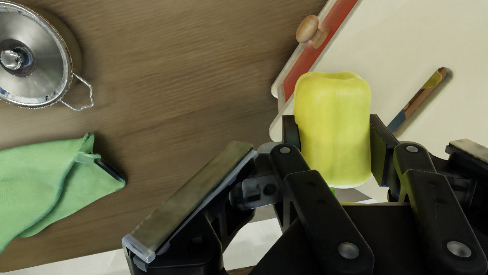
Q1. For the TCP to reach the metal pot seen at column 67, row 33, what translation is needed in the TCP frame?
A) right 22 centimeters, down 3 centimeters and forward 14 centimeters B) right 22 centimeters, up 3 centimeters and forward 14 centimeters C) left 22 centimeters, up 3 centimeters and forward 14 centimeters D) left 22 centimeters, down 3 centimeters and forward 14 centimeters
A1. C) left 22 centimeters, up 3 centimeters and forward 14 centimeters

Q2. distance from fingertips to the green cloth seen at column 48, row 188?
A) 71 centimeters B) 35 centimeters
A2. B) 35 centimeters

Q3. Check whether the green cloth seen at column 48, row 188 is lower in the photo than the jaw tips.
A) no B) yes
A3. B) yes

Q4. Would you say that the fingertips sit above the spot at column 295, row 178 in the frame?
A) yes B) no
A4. A) yes

